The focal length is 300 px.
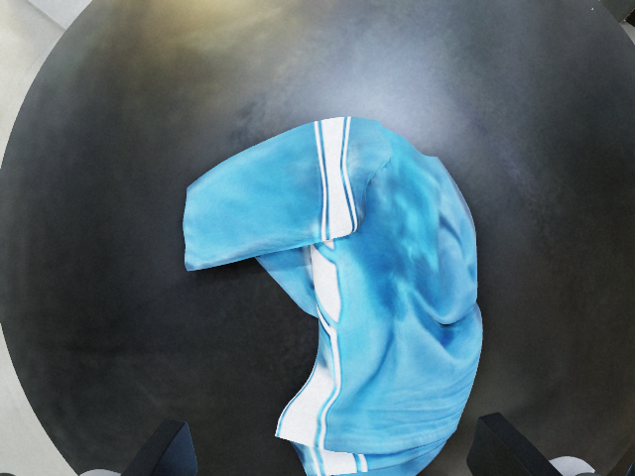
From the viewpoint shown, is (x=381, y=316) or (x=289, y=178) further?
(x=289, y=178)

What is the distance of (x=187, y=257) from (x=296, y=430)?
0.154 m

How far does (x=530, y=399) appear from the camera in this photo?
0.192m

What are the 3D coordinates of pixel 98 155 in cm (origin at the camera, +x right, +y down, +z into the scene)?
(-24.5, -9.3, 27.1)

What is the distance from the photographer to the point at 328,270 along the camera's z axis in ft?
0.638

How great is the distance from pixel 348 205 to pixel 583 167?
9.27 inches

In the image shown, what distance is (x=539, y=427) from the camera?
0.186 meters

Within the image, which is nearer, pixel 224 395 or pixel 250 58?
pixel 224 395

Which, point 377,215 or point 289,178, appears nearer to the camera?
point 377,215

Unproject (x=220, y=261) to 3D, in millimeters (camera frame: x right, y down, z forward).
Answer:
(-72, 17, 217)

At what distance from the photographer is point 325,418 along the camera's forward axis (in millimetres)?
182

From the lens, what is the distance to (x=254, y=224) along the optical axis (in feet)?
0.718

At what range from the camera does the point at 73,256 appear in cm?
26.4

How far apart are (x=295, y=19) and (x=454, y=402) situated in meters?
0.366

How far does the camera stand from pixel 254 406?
22.3 cm

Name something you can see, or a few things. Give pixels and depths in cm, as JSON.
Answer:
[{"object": "blue kitchen towel", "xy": [304, 195], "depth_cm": 21.2}]

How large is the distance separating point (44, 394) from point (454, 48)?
2.126 ft

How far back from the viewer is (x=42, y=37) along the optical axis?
0.852m
